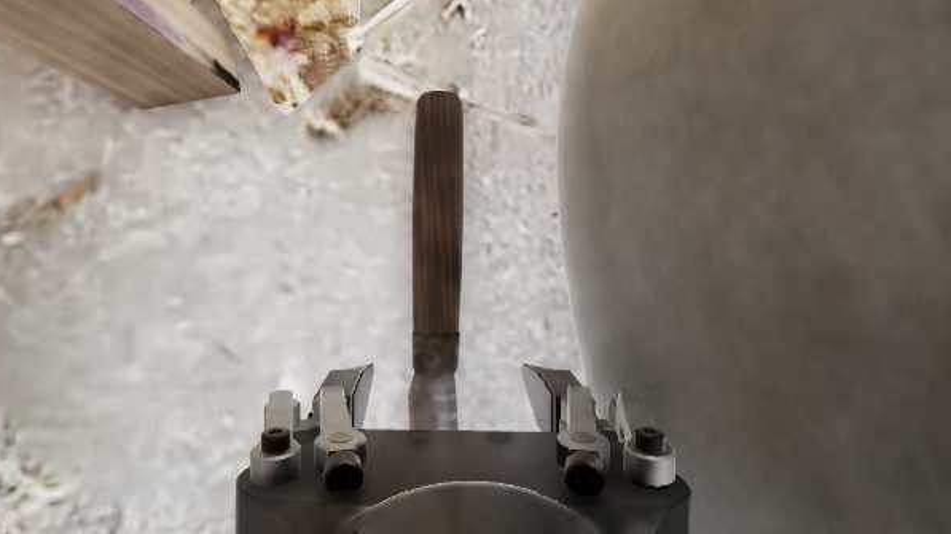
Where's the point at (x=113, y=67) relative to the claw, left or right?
Left.
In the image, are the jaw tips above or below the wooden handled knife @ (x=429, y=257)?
Below.
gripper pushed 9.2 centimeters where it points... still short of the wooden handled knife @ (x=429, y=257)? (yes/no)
No.
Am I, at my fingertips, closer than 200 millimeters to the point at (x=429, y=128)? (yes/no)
Yes.
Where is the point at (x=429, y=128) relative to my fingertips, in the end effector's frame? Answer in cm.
Left 0.8 centimeters, then up 10.6 centimeters, then forward 5.1 centimeters.
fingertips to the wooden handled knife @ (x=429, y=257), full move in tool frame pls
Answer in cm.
Left 0.8 centimeters, then up 4.2 centimeters, then forward 4.2 centimeters.
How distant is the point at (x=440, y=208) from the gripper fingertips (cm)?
7.9 centimeters.
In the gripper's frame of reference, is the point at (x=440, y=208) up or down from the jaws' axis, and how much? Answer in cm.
Up 6.6 centimeters.
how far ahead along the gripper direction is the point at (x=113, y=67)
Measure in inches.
0.4 inches.
